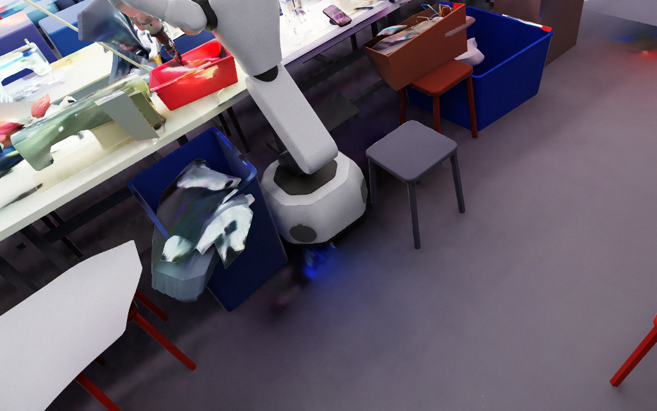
Query: Calculate the distance from the orange-brown container near <403, 68> to the stool near <433, 81>. Measure in meters. Leave out the unit.
Result: 0.18
Query: Depth to the stool near <433, 81>, please. Measure in meters. Leave out the unit.
Result: 2.42
Query: What's the additional depth of the smartphone near <341, 18> compared with the spot at pixel <179, 19> (meters)? Leave out the unit.
Result: 0.76
Query: Which of the spot at pixel <161, 209> or the orange-brown container near <403, 68> is the shorter distance from the camera?
Result: spot at pixel <161, 209>
Query: Between the spot at pixel <196, 159> and the spot at pixel <201, 212>, which is further from where the shot was taken?
Result: spot at pixel <196, 159>
